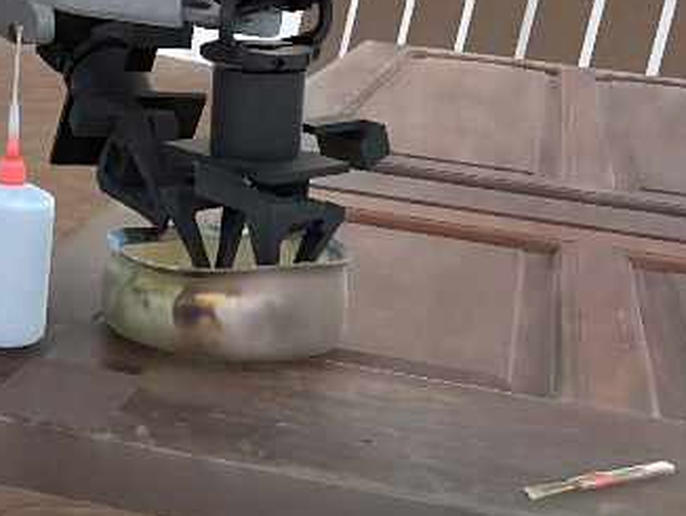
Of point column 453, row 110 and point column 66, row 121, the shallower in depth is point column 66, row 121.
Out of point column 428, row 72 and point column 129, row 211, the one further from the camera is point column 428, row 72.
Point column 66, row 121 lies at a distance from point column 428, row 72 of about 1.57 meters.
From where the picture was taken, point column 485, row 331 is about 1.00 meters away.
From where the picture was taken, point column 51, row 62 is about 1.06 meters away.
